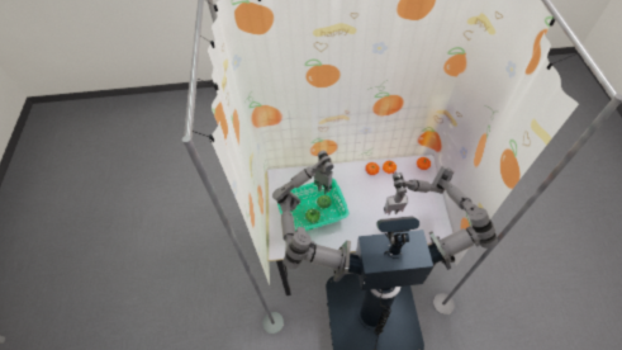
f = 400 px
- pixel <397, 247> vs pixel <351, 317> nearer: Pixel <397, 247>.
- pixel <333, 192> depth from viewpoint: 226 cm.
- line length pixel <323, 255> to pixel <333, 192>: 68 cm.
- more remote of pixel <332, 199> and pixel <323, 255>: Pixel <332, 199>.
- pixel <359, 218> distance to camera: 222 cm.
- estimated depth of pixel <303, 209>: 226 cm.
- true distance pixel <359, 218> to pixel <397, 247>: 69 cm.
